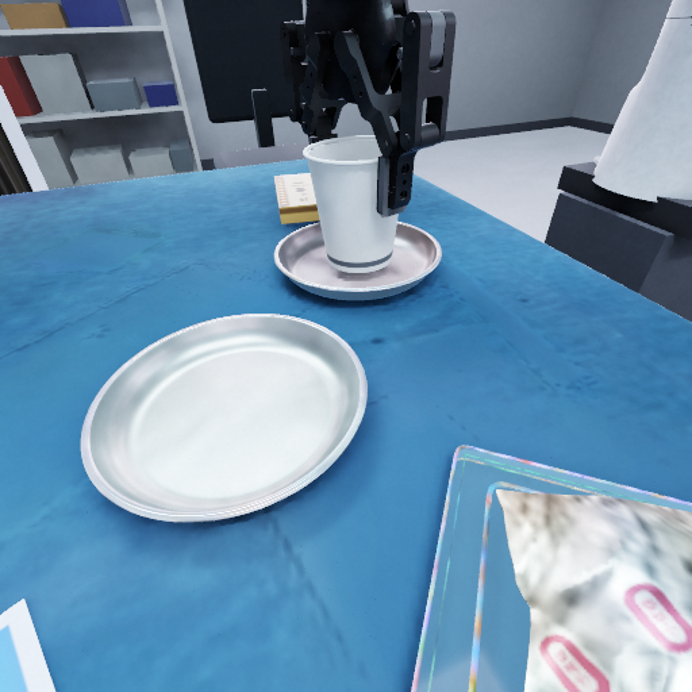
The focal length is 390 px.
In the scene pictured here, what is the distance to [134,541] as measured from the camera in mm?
157

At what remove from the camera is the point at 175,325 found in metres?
0.28

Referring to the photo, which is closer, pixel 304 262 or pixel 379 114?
pixel 379 114

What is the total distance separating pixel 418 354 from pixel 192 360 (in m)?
0.14

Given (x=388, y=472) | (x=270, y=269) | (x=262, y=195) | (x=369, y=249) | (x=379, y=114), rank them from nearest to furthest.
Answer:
(x=388, y=472) < (x=379, y=114) < (x=369, y=249) < (x=270, y=269) < (x=262, y=195)

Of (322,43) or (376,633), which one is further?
(322,43)

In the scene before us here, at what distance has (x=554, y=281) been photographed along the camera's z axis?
306 millimetres

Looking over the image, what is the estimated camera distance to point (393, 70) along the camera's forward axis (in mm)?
225

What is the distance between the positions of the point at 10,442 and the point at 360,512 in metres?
0.18

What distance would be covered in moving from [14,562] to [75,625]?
41 mm

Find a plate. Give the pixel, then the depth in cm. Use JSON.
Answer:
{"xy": [291, 396], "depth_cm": 21.4}

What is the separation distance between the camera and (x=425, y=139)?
21.5cm

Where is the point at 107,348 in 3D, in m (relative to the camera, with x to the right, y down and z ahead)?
(-0.157, 0.001, 0.257)

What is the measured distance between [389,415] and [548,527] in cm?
9.9

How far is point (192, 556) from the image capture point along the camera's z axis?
0.15 meters

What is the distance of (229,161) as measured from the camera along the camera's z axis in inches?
54.56

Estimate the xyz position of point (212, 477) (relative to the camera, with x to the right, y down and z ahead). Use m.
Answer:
(-0.060, 0.059, 0.176)

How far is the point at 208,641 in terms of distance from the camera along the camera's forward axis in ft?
0.43

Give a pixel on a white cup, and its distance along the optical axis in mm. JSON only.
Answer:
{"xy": [371, 235], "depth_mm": 282}
